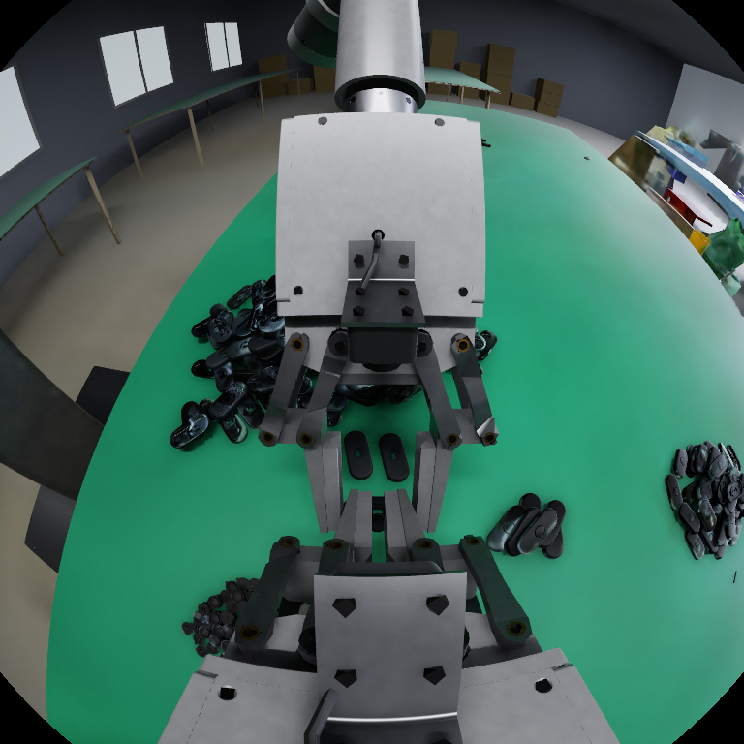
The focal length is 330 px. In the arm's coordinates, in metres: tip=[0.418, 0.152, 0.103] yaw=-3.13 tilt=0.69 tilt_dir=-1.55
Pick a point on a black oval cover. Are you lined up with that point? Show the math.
Black oval cover: pixel (356, 464)
Where the gripper would land if lowered straight down: (376, 526)
Error right in the image ≈ -0.017 m
Error up in the image ≈ 0.052 m
Image right, in the arm's axes = (cos(yaw), sin(yaw)) = (cos(-3.13), sin(-3.13)) = (-1.000, -0.012)
Image up, in the arm's axes = (-sin(yaw), cos(yaw)) = (0.012, -1.000)
Move = error right × image right + error up × image up = -0.017 × (-1.000, -0.012) + 0.052 × (0.012, -1.000) = (0.018, -0.052) m
Target = tip + move = (0.418, 0.152) + (0.018, -0.052) = (0.436, 0.100) m
Length of the move = √(0.018² + (-0.052)²) = 0.055 m
Lined up (within 0.02 m)? 0.055 ≥ 0.02, so no
